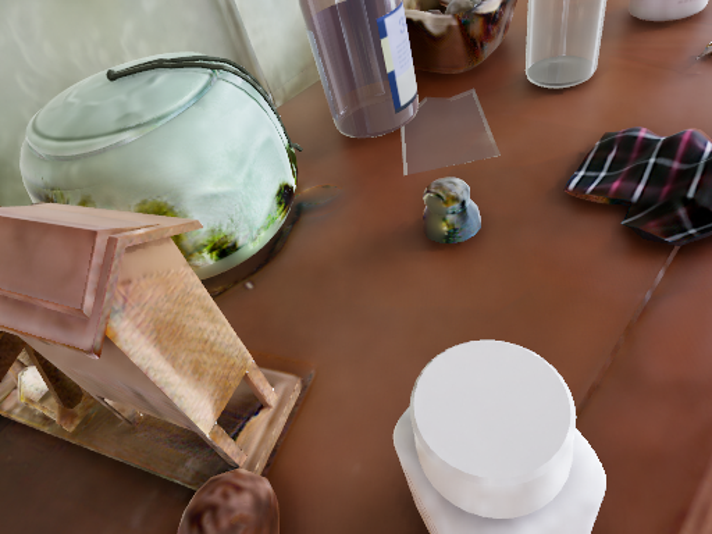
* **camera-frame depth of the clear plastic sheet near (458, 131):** 0.309 m.
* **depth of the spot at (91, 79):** 0.244 m.
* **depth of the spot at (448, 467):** 0.097 m.
